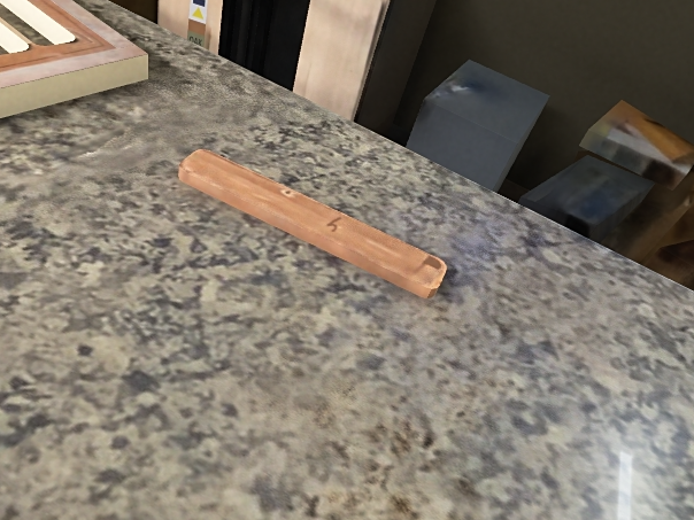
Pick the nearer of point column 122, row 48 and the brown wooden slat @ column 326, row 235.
the brown wooden slat @ column 326, row 235
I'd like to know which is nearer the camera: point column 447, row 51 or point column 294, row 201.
point column 294, row 201
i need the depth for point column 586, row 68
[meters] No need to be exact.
about 1.85 m
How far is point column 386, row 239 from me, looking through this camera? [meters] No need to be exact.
about 0.24 m
